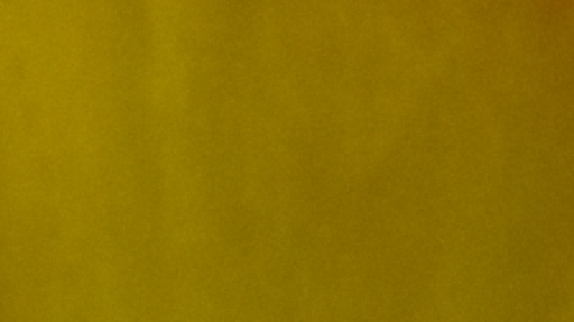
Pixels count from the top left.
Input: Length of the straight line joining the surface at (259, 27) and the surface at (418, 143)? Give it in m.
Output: 0.025 m.
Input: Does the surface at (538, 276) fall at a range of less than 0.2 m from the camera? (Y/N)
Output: Y.
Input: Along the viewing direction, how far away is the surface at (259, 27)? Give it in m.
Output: 0.104 m.
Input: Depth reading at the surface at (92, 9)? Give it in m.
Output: 0.100 m.
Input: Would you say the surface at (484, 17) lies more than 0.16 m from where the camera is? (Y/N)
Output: N.
